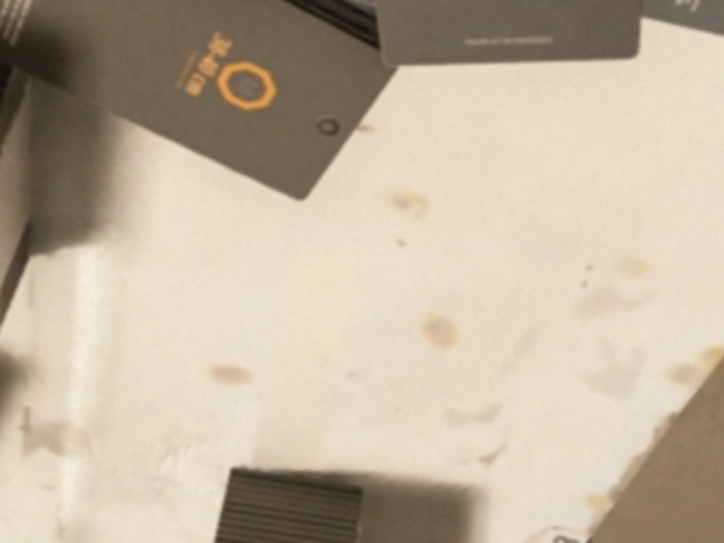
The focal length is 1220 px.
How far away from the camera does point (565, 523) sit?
0.450m

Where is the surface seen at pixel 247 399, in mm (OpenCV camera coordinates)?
(-40, 44, 423)

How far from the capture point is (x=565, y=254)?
351mm

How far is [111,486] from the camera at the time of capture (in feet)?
1.562

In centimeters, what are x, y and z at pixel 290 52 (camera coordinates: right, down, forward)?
(-1.5, -4.7, 26.5)

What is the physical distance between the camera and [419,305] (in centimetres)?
37.6

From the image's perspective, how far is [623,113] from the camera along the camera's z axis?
1.026ft

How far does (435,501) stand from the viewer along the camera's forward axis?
1.481ft

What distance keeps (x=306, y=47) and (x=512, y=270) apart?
0.120m

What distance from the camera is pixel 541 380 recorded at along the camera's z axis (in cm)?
39.3

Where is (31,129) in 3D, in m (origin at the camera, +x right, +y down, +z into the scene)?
(-0.093, -0.040, 0.347)

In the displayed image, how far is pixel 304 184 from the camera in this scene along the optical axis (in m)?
0.293

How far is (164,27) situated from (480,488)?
9.31 inches

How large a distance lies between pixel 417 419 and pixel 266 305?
71 millimetres

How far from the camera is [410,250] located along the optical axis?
1.179 ft
